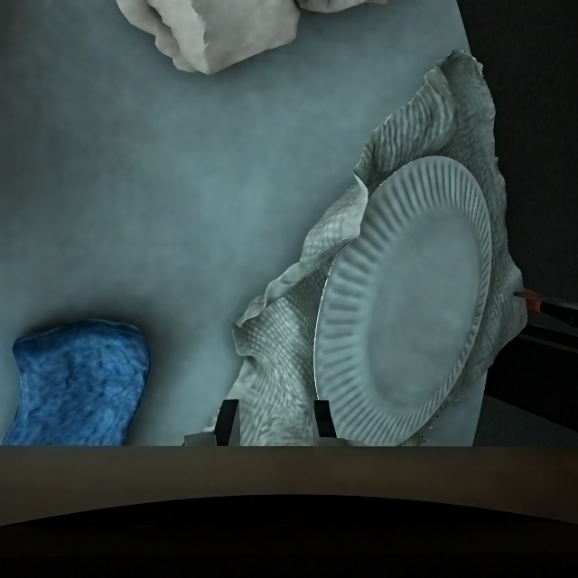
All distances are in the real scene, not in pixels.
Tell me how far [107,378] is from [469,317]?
29.2cm

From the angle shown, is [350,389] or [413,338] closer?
[350,389]

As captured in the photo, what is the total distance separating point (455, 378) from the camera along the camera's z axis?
1.370 ft

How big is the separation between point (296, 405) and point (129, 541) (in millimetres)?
279

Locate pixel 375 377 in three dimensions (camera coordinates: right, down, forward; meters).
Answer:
(0.059, 0.060, 0.308)

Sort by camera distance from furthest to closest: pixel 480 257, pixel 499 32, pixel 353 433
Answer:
pixel 499 32, pixel 480 257, pixel 353 433

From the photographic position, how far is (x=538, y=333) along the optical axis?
97.1 cm

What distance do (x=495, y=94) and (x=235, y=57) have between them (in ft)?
5.345

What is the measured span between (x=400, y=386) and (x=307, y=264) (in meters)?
0.144

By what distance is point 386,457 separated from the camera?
0.021 metres

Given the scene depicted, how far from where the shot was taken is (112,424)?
249mm

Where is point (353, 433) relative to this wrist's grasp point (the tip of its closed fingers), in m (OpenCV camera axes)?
(0.052, 0.046, 0.119)

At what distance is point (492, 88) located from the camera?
1551mm

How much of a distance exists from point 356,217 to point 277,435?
150 mm

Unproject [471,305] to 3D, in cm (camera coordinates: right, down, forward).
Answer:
(15.6, 1.4, 38.5)

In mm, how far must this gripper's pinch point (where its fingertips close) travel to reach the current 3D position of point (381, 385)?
134

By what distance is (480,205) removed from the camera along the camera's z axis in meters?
0.371

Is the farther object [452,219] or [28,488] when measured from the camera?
[452,219]

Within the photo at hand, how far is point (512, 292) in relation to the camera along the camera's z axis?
1.525ft

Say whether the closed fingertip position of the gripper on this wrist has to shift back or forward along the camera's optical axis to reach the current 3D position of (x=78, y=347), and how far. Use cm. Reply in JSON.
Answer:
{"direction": "forward", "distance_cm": 2.5}

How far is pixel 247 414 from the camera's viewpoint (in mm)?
305

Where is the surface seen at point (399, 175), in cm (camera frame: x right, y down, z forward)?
(7.1, -7.3, 28.9)

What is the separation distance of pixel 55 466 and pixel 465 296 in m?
0.386

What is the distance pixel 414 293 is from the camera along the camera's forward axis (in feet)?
1.042

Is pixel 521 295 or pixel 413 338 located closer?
pixel 413 338

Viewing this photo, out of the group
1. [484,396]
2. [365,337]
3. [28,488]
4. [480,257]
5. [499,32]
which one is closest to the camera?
[28,488]

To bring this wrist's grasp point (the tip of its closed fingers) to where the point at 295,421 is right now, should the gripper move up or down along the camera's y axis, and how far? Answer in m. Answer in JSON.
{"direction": "down", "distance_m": 0.029}
